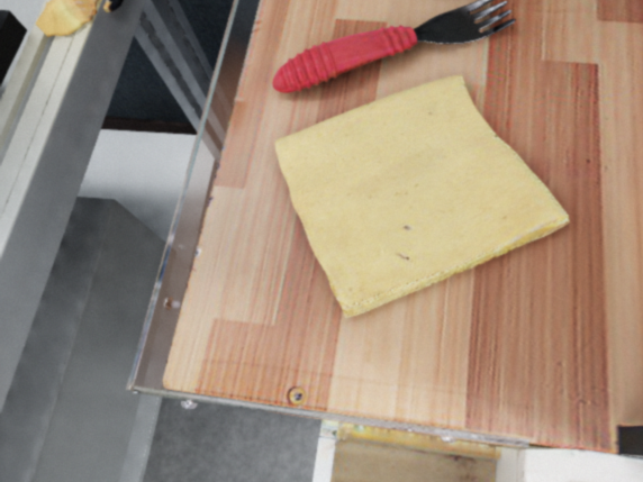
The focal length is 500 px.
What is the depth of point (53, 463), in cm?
45.0
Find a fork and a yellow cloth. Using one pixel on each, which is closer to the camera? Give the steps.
Fork: pixel (351, 53), depth ≈ 27.1 cm
Yellow cloth: pixel (449, 205), depth ≈ 24.4 cm
Depths: 24.4 < 27.1
Answer: yellow cloth
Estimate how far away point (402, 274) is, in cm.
23.5
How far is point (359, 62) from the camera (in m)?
0.27
